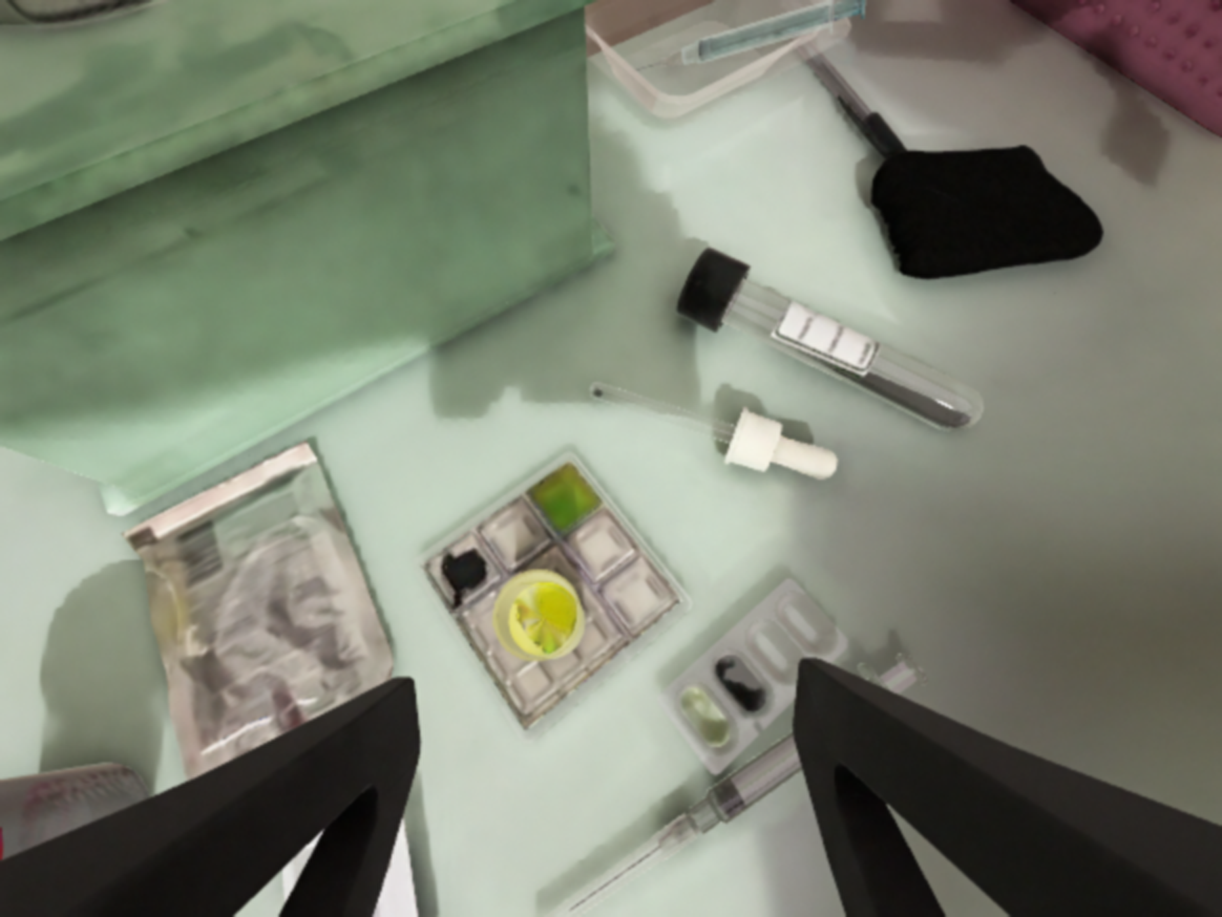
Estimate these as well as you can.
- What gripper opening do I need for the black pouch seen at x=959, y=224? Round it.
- My estimate is 2 inches.
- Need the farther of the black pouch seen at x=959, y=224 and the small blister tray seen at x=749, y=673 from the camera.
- The black pouch is further.
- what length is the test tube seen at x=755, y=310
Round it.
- Somewhere around 4 inches.
